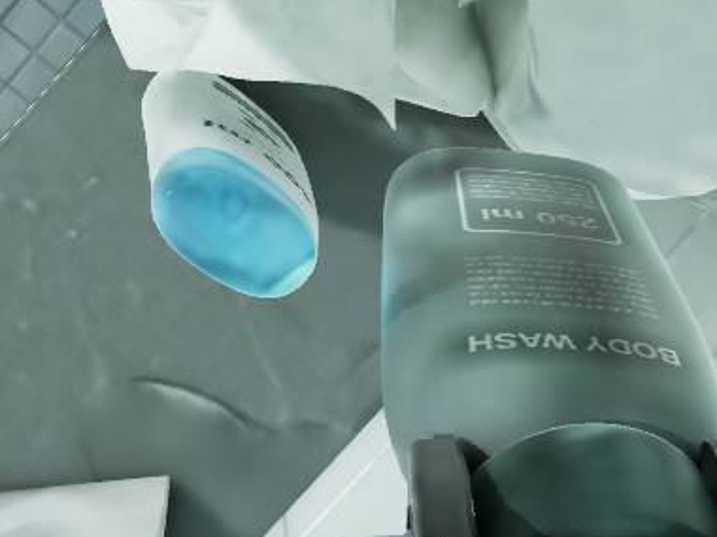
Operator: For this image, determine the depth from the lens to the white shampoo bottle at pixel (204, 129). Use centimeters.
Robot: Close to 31.8 cm.
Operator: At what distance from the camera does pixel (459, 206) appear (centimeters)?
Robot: I'd say 22.1 cm.
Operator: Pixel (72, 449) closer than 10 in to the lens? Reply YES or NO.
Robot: NO
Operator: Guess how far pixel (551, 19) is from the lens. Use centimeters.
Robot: I'd say 29.9 cm.
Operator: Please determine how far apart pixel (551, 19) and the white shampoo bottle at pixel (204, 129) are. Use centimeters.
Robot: Looks like 10.2 cm.
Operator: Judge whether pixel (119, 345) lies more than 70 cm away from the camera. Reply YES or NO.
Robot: NO
